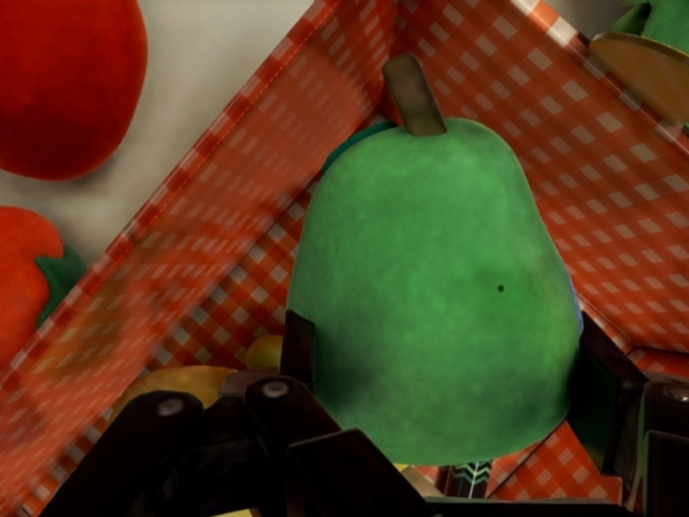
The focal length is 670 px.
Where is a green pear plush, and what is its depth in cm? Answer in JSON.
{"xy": [442, 374], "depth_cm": 14.4}
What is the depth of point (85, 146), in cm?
21.1
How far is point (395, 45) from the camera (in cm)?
19.1
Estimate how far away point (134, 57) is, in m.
0.199
